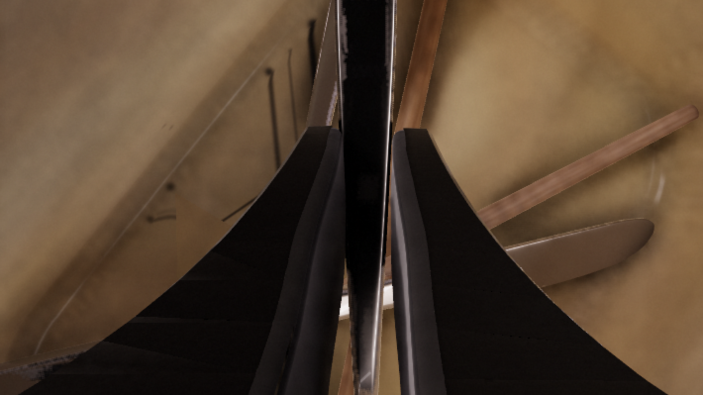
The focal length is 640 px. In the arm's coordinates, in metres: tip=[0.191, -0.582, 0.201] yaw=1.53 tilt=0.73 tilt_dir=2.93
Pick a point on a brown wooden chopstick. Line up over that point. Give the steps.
Brown wooden chopstick: pixel (673, 123)
Where the gripper would land: (324, 195)
Gap right in the image ≈ 0.114 m
Gap up in the image ≈ 0.023 m
Image right, in the arm's axes = (cos(yaw), sin(yaw)) = (cos(1.53), sin(1.53)) = (0.041, 0.999)
Image up, in the arm's axes = (-sin(yaw), cos(yaw)) = (-0.999, 0.041)
Move = gap right · image right + gap up · image up = 0.114 · (0.041, 0.999) + 0.023 · (-0.999, 0.041) = (-0.018, 0.115) m
Target = tip + move = (0.191, -0.582) + (-0.018, 0.115) = (0.173, -0.467) m
Distance to move = √((-0.018)² + 0.115²) = 0.116 m
Already lined up (within 0.02 m)? 0.116 ≥ 0.02, so no
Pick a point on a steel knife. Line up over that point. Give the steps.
Steel knife: pixel (559, 254)
Where the gripper would land: (324, 195)
Gap right in the image ≈ 0.079 m
Gap up in the image ≈ -0.021 m
Image right, in the arm's axes = (cos(yaw), sin(yaw)) = (cos(1.53), sin(1.53)) = (0.041, 0.999)
Image up, in the arm's axes = (-sin(yaw), cos(yaw)) = (-0.999, 0.041)
Move = gap right · image right + gap up · image up = 0.079 · (0.041, 0.999) + (-0.021) · (-0.999, 0.041) = (0.024, 0.078) m
Target = tip + move = (0.191, -0.582) + (0.024, 0.078) = (0.215, -0.504) m
Distance to move = √(0.024² + 0.078²) = 0.082 m
Already lined up (within 0.02 m)? 0.082 ≥ 0.02, so no
